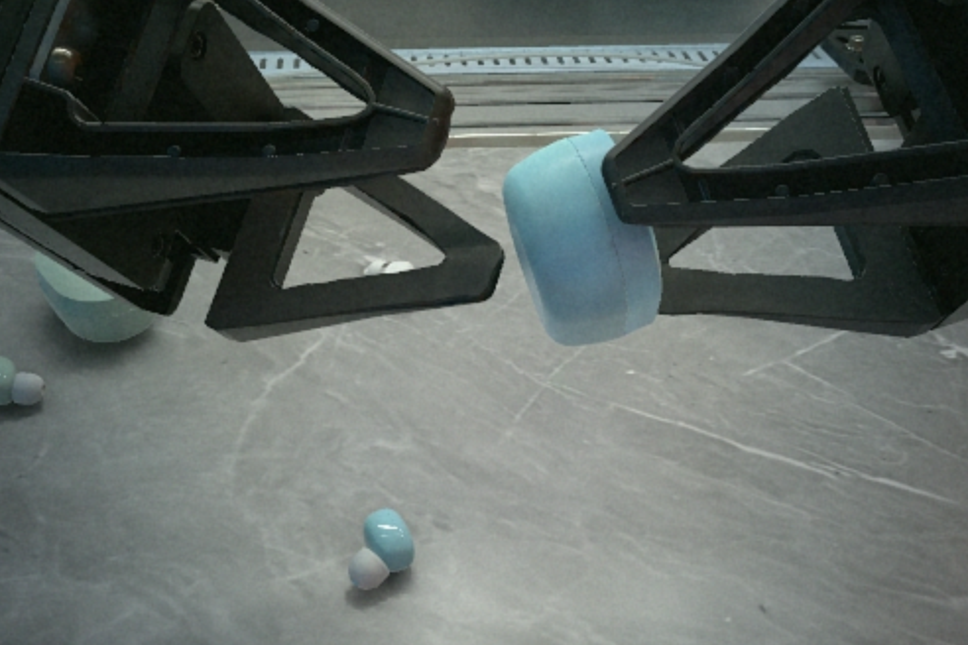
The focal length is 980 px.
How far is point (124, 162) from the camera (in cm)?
17.2
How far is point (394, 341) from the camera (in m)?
0.41
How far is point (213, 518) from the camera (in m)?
0.33
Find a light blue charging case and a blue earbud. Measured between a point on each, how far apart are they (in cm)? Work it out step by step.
Light blue charging case: pixel (583, 252), depth ≈ 19.5 cm
Blue earbud: pixel (388, 553), depth ≈ 30.5 cm
Gap across the image ≈ 9.3 cm
Depth gap = 30.5 − 19.5 = 11.0 cm
Total distance = √(gap across the image² + depth gap²) = √(9.3² + 11.0²) = 14.4 cm
